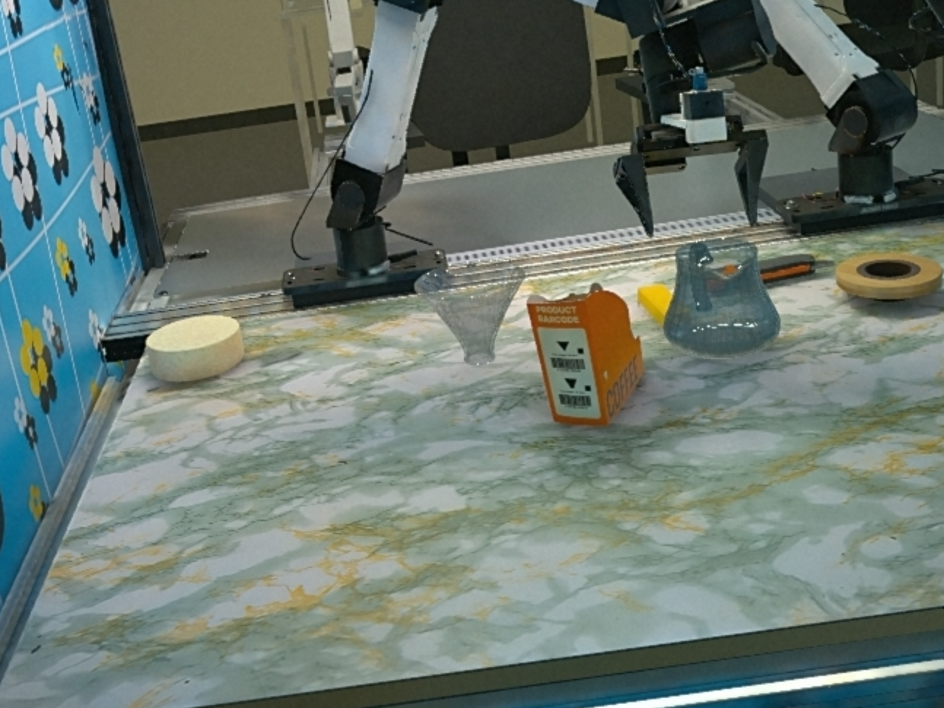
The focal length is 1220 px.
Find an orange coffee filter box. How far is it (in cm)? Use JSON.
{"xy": [591, 370], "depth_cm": 103.6}
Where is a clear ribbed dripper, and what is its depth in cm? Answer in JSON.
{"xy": [458, 302], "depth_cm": 115.7}
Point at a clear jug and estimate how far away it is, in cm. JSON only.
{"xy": [718, 320], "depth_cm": 112.6}
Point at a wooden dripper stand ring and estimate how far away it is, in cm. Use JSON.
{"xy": [900, 272], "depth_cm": 124.5}
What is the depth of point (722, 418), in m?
1.03
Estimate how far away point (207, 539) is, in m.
0.96
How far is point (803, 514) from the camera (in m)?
0.88
